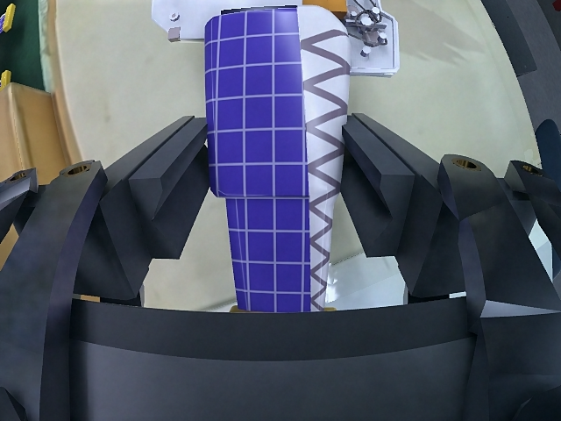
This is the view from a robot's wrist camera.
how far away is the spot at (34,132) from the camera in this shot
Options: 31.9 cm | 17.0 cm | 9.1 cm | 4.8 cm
17.0 cm
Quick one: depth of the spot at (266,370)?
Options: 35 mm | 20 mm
20 mm
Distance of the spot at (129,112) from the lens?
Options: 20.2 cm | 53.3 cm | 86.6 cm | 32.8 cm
20.2 cm
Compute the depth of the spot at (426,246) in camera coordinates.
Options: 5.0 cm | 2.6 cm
5.0 cm
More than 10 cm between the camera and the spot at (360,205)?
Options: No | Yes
No
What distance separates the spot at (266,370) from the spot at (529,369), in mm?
20 mm
